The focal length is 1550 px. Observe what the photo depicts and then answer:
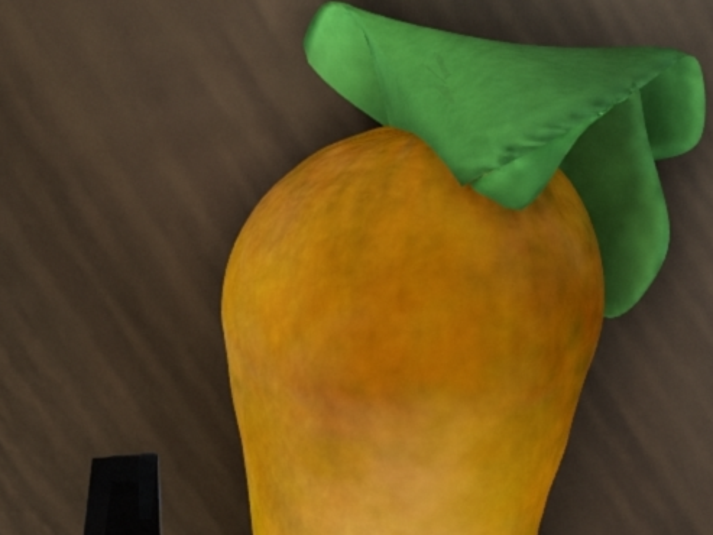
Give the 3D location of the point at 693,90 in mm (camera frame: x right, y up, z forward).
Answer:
(39, 20, 182)

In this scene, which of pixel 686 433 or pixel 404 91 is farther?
pixel 686 433

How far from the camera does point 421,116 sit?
0.166 meters

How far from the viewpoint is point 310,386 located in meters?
0.164

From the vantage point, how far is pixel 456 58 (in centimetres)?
16.9

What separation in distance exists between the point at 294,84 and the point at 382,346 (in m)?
0.045

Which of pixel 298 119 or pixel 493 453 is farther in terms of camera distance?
pixel 298 119

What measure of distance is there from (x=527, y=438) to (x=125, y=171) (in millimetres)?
61

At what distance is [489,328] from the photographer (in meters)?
0.159

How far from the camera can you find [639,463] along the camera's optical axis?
213 mm

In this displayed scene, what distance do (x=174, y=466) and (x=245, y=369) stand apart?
0.123 ft

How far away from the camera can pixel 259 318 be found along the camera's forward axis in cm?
16.7

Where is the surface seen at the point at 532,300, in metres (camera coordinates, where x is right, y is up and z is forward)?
(0.018, -0.003, 0.161)

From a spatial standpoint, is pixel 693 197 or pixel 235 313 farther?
pixel 693 197

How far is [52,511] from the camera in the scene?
0.204 meters

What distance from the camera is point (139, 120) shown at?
190 millimetres
